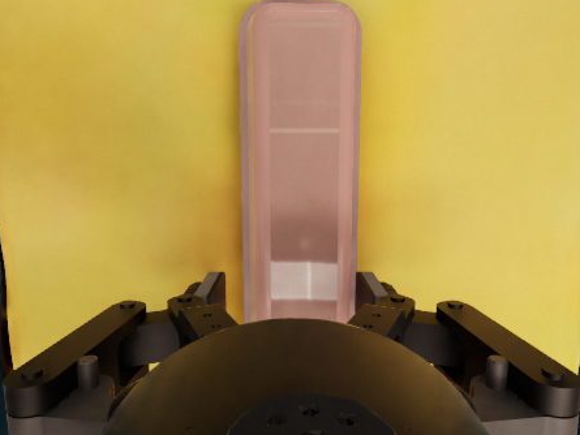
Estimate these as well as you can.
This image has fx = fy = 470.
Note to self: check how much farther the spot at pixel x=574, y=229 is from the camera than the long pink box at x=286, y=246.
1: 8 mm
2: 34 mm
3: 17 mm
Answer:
2
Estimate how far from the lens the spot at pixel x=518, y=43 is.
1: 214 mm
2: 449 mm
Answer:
1
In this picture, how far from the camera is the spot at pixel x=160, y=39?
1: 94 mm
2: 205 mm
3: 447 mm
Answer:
2
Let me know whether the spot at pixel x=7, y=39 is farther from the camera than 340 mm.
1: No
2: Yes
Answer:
1
